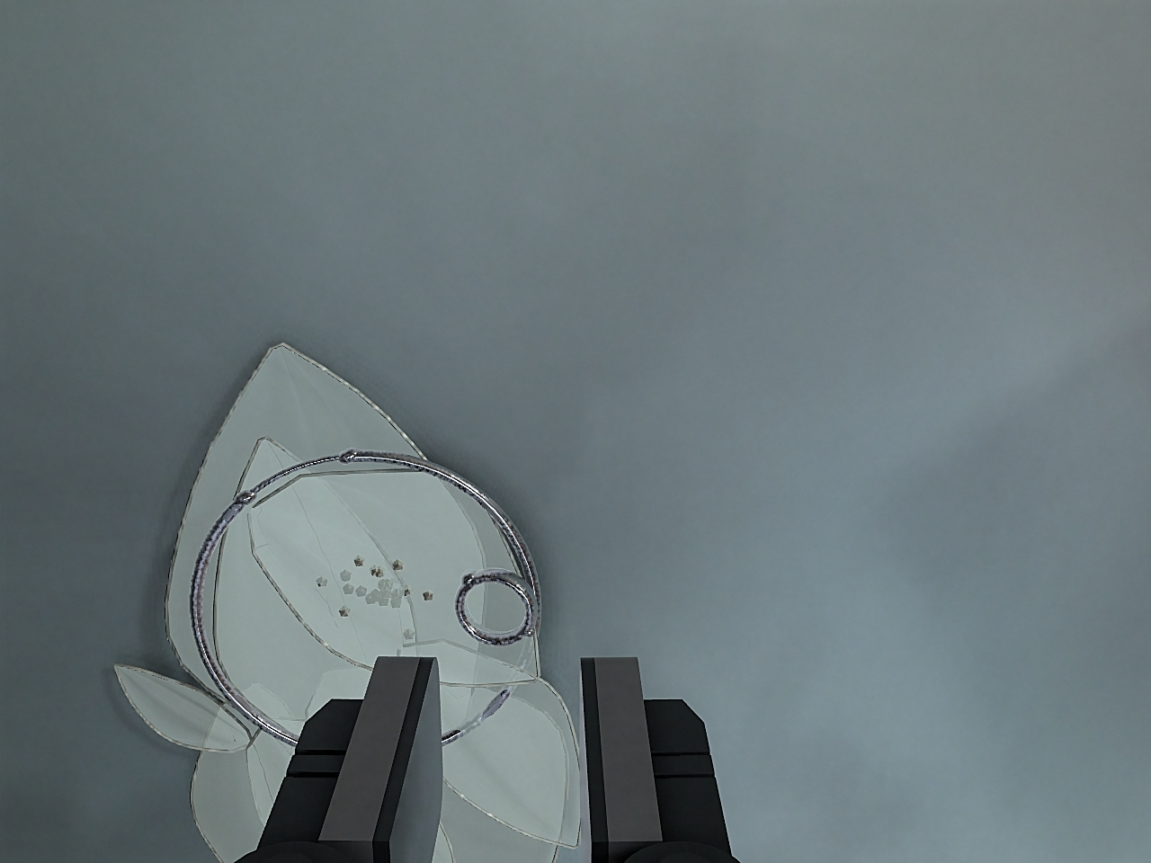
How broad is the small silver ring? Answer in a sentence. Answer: That'd be about 1.2cm.
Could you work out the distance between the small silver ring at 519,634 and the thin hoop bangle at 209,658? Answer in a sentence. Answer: I get 4.6cm.
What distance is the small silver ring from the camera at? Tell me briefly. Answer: 20.1cm or so.
